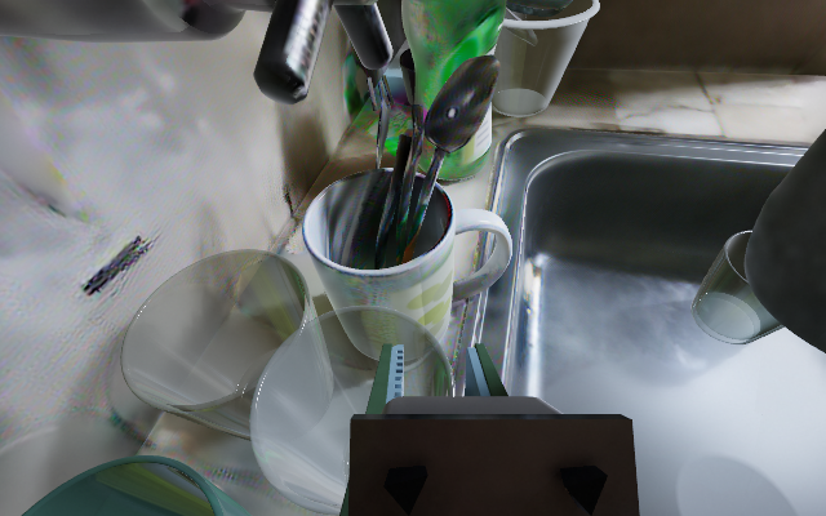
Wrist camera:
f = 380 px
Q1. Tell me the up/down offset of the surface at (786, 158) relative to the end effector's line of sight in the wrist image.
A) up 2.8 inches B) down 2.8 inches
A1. A

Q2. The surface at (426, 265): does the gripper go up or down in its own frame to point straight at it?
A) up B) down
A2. A

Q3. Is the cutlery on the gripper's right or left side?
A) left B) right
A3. B

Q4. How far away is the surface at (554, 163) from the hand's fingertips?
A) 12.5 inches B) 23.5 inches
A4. A

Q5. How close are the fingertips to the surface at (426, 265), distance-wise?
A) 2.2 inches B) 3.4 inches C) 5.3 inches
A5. A

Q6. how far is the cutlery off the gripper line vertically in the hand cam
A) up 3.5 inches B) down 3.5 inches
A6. A

